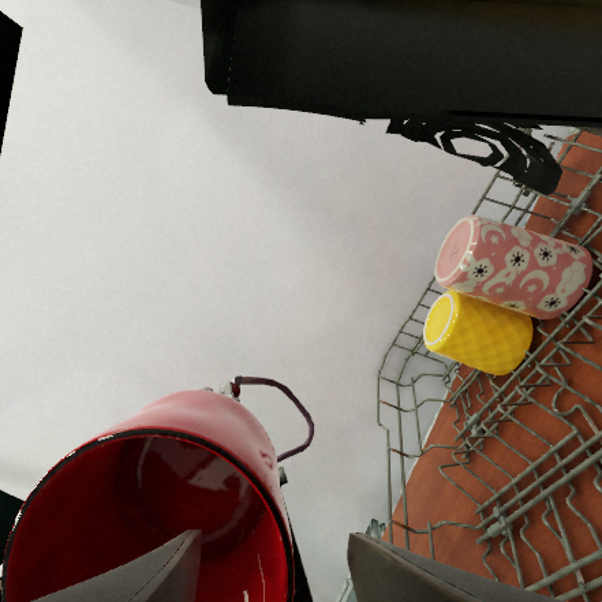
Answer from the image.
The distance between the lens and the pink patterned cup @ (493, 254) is 354 millimetres.
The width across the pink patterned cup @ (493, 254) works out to 85 millimetres.
